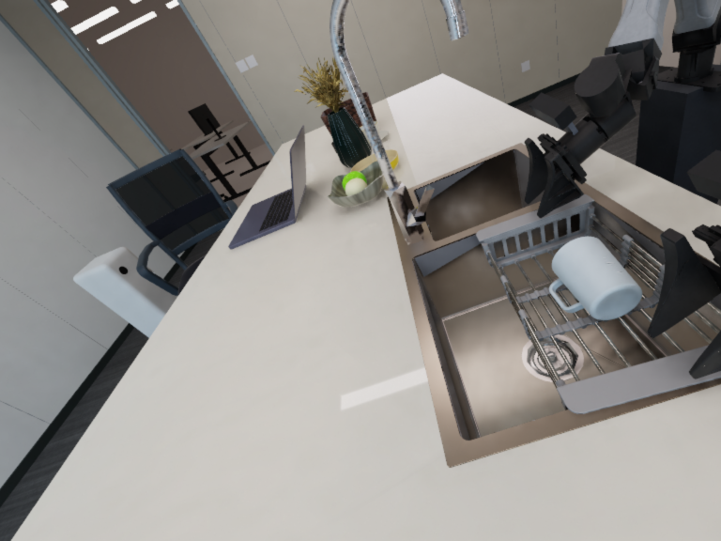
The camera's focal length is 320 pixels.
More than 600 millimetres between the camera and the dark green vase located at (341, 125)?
Yes

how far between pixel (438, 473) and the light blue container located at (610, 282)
Approximately 342 millimetres

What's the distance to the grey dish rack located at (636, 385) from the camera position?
Approximately 311 millimetres

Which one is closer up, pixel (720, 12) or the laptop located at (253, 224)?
Pixel (720, 12)

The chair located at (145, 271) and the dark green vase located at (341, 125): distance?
Approximately 1407 millimetres

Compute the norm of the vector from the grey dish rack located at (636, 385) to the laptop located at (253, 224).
Approximately 1176 millimetres

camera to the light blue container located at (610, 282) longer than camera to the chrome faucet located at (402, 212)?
No

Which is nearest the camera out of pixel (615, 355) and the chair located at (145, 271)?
Pixel (615, 355)

